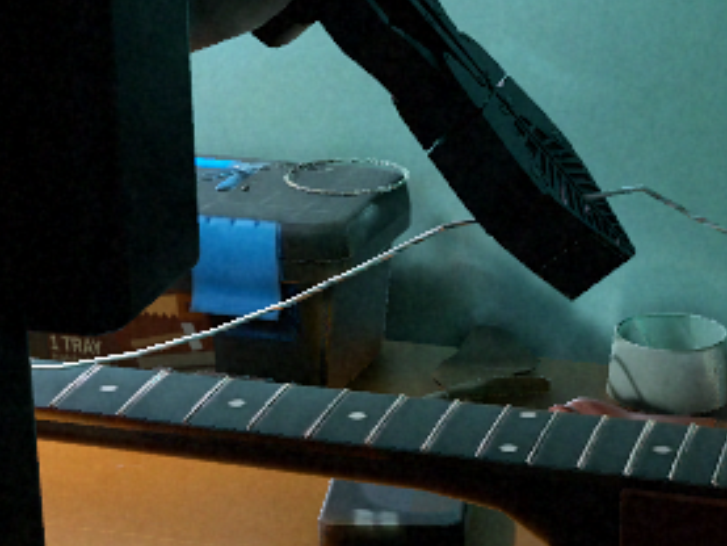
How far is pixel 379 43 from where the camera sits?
732 millimetres

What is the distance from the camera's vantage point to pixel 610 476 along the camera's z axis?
0.777 metres

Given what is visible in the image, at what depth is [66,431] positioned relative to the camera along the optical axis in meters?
0.850

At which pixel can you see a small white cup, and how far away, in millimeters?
(654, 358), 1061 millimeters

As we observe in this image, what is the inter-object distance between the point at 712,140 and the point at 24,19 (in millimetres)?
675

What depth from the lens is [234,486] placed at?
1004mm

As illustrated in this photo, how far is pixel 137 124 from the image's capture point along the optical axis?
0.481m

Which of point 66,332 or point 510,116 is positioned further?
point 510,116

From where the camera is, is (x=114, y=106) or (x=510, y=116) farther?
(x=510, y=116)

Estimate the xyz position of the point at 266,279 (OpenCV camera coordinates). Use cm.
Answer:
(-4.6, 0.3, 106.0)

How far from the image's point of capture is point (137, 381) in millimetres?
870

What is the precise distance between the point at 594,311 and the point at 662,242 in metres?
0.053

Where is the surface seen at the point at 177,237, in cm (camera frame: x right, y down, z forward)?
(-4.3, -0.8, 50.8)

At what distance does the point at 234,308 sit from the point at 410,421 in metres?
0.260

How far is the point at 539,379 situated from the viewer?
109.4 centimetres

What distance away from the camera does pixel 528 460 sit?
0.787 m

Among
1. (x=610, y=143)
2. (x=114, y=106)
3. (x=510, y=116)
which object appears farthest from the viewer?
(x=610, y=143)

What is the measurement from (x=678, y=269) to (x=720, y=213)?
0.037 m
